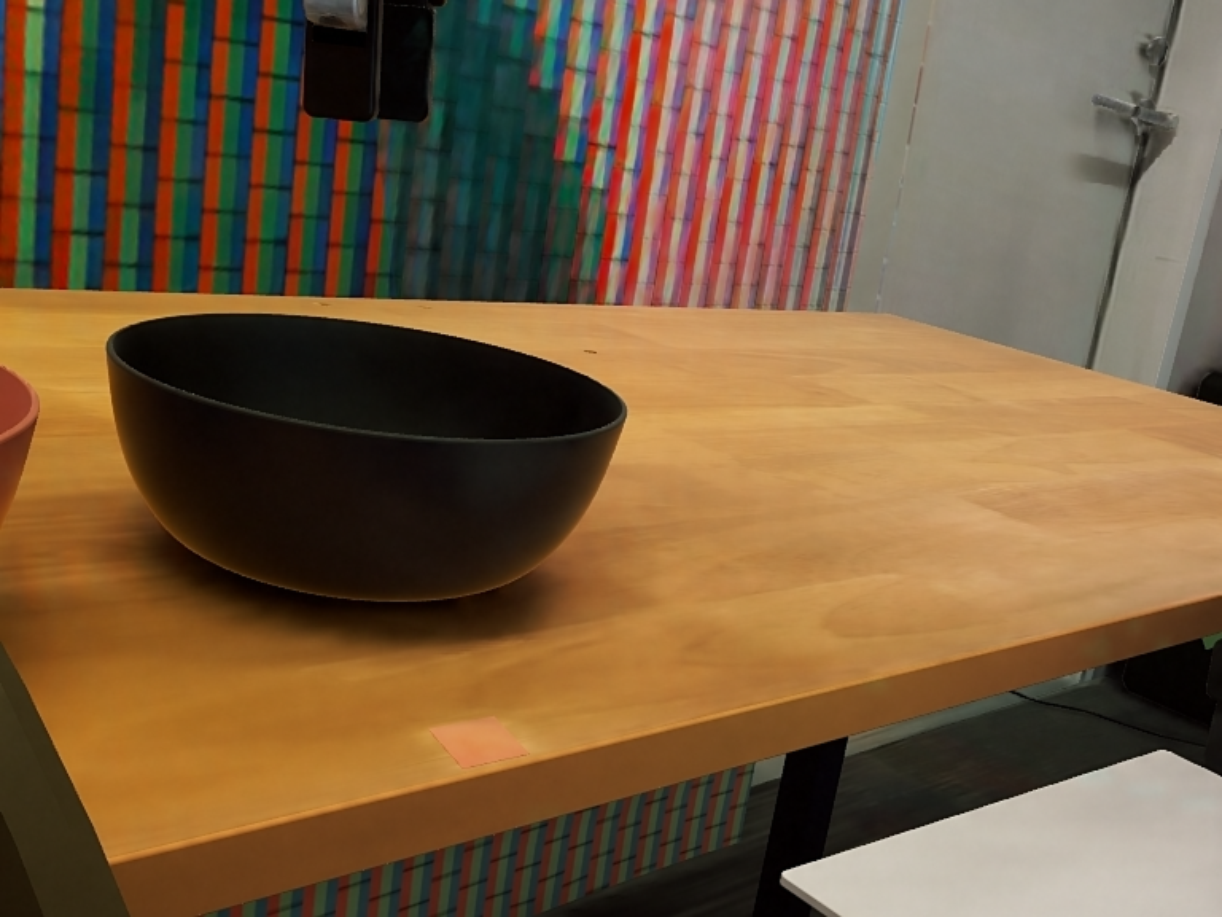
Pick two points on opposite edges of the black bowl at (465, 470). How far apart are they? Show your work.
Actual size: about 14.8 cm
Opposite edges: (116, 426), (596, 494)
Size in the image = sqrt((596 - 116)^2 + (494 - 426)^2) = 485 px
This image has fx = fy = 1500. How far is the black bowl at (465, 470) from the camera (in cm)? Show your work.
Depth = focal length * actual size / size in the image = 1500 * 14.8 / 485 = 45.8 cm
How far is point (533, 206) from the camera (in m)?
1.410
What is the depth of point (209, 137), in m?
1.166
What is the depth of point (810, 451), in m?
0.792
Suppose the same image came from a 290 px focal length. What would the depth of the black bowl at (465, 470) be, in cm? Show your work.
Depth = focal length * actual size / size in the image = 290 * 14.8 / 485 = 8.8 cm
